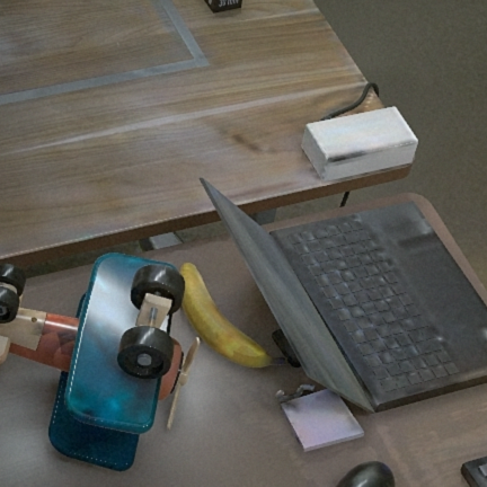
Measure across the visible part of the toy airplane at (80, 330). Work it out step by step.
True size ≈ 23.3 cm
Endpoints: (49, 441), (102, 255)
Size in the image = √((102 − 49)² + (441 − 255)²) = 193 px
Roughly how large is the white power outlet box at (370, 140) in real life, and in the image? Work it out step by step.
True size ≈ 14.9 cm
Endpoints: (305, 155), (412, 131)
Size in the image = √((412 − 305)² + (155 − 131)²) = 110 px
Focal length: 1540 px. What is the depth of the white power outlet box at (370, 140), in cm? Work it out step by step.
Distance from the camera = focal length × true size ÷ size in the image = 1540 × 14.9 ÷ 110 = 208.6 cm
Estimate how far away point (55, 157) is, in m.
1.996
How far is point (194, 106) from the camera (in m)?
2.114
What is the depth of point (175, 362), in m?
1.770
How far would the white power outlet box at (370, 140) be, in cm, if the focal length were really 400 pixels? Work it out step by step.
Distance from the camera = focal length × true size ÷ size in the image = 400 × 14.9 ÷ 110 = 54.2 cm
